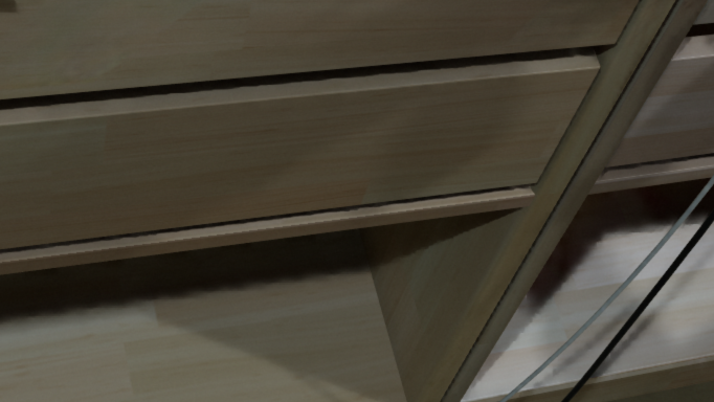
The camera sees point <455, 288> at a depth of 44 inches.
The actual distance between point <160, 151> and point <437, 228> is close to 15 inches.
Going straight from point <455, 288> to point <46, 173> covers 16 inches.
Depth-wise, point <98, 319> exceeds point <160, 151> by 18 inches.
